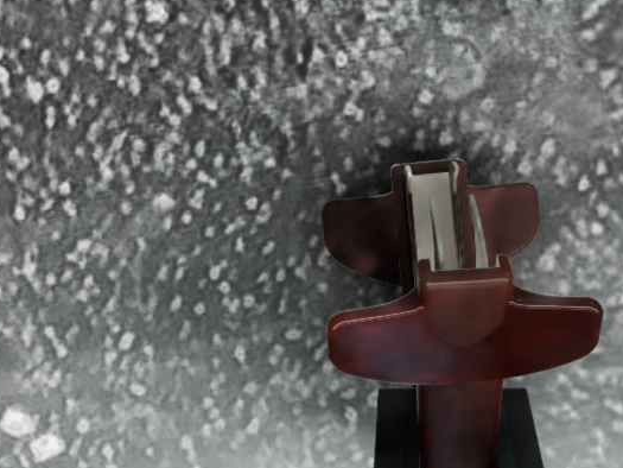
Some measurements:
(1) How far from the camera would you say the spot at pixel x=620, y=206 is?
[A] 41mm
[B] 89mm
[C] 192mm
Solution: [C] 192mm
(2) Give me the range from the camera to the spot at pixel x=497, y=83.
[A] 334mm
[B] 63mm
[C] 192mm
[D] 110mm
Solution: [C] 192mm
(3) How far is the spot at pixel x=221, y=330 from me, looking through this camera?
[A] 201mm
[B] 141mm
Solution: [A] 201mm
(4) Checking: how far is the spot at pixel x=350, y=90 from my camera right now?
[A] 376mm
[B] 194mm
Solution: [B] 194mm
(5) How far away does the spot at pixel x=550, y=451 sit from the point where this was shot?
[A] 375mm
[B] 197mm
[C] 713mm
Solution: [B] 197mm
